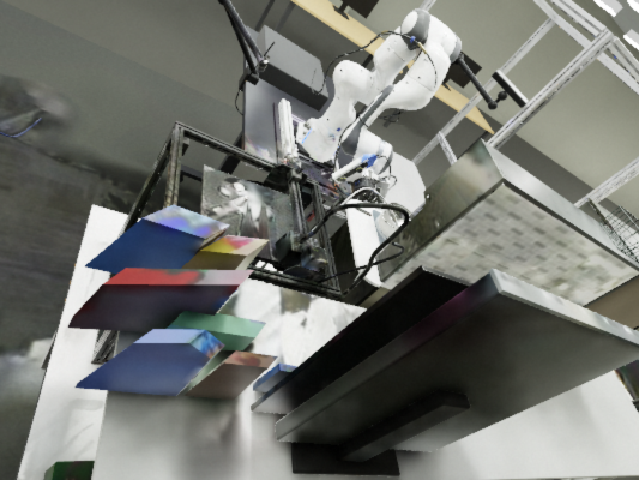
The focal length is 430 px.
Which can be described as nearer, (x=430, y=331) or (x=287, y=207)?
(x=430, y=331)

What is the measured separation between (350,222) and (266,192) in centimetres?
22.9

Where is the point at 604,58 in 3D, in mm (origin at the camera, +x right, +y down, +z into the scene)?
(1530, -974, 2244)

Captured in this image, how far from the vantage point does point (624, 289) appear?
114.4cm

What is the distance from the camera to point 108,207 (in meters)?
2.41

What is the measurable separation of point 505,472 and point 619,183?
5.577 feet

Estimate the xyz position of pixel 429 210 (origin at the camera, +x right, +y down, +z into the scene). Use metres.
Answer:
(0.249, -0.066, 0.958)

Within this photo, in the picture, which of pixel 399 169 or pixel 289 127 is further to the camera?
pixel 399 169

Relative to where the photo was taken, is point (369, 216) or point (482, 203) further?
point (369, 216)

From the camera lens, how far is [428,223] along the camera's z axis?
37.25 inches

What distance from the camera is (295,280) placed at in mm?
928

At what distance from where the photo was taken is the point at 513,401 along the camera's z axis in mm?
656

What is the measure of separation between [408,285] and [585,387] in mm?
1321

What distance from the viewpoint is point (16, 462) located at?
5.011 ft

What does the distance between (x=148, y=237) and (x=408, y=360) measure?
409 mm

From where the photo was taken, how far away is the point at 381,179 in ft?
4.58

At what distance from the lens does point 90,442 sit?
952 mm
